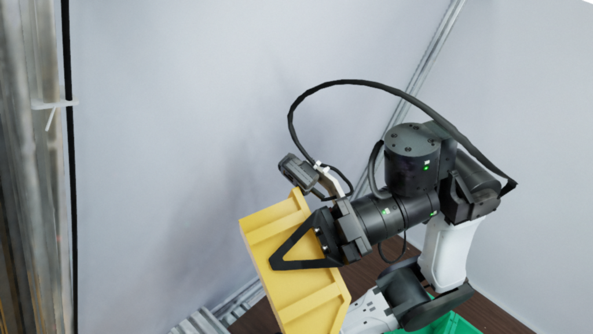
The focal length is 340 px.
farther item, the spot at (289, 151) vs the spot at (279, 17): The spot at (289, 151).
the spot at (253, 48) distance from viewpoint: 17 inches.
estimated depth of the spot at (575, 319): 40 inches.
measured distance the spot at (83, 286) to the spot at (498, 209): 43 inches.
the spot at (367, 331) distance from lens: 22 inches.
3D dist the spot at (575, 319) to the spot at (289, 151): 40 inches.
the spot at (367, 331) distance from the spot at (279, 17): 19 inches.
